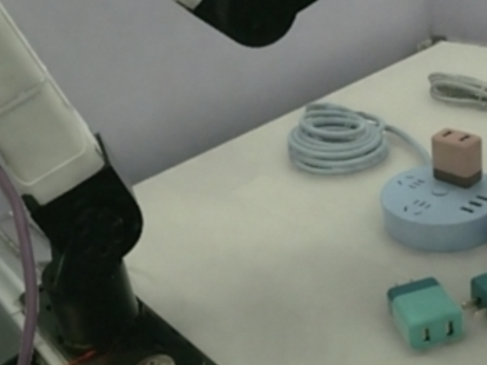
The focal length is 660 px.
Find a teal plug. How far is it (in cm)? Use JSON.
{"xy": [432, 322], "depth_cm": 46.1}
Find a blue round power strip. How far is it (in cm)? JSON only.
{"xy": [433, 203], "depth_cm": 58.7}
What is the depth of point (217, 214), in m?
0.690
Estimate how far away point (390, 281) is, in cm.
54.7
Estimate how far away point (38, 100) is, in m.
0.419
